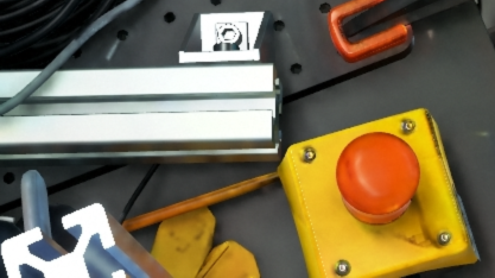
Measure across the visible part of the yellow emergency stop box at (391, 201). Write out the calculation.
Real size ~ 7.7 cm
Edge pixels: (296, 230), (453, 184)
Size in the image = sqrt((453 - 296)**2 + (230 - 184)**2) = 164 px
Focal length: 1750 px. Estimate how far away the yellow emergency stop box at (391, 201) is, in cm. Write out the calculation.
Distance = focal length * real size / size in the image = 1750 * 7.7 / 164 = 82.2 cm
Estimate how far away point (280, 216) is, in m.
0.873
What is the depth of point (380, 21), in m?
0.885
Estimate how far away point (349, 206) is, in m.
0.788
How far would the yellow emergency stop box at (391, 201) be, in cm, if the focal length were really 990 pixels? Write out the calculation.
Distance = focal length * real size / size in the image = 990 * 7.7 / 164 = 46.5 cm
